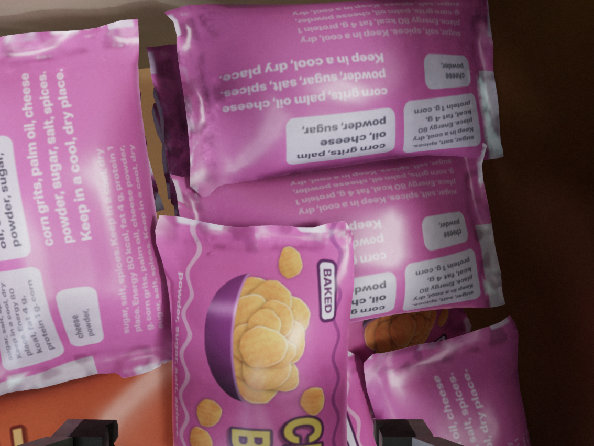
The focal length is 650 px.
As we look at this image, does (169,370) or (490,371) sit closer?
(169,370)

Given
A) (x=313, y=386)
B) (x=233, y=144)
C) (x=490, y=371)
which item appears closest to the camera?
(x=313, y=386)

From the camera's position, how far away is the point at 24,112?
0.22m

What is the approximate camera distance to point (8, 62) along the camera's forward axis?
0.756ft

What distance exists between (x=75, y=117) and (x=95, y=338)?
0.08 metres

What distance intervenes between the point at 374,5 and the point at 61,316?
0.17 metres

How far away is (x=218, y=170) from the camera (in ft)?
0.82

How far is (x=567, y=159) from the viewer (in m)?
0.24

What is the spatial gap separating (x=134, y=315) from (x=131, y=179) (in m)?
0.05

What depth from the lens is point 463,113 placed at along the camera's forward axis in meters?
0.27

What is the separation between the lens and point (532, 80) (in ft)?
0.82

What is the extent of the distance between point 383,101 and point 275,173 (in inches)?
1.96

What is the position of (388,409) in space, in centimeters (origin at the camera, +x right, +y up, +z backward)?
(3.8, -7.8, -27.2)

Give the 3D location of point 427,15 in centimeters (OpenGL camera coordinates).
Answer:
(5.1, 8.1, -25.5)

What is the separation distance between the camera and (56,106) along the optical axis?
22.6 cm

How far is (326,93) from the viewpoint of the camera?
24.0 centimetres

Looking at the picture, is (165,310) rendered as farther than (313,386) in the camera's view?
Yes
